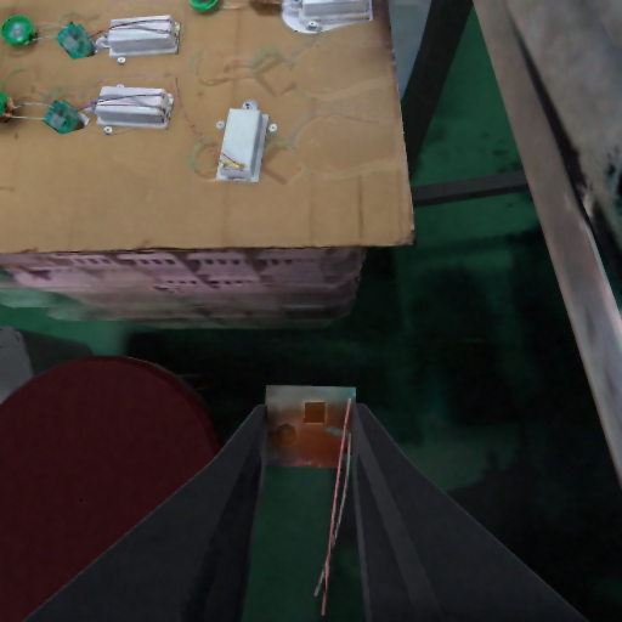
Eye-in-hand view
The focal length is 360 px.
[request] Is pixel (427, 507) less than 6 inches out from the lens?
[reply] Yep
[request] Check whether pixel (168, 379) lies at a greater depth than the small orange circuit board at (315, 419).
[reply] Yep
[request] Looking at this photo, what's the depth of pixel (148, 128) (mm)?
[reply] 301 millimeters
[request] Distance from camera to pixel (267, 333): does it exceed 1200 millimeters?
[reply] Nope
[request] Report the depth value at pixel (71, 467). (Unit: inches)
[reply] 15.0 inches
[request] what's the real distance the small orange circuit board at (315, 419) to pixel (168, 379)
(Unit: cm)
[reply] 33.0 centimeters
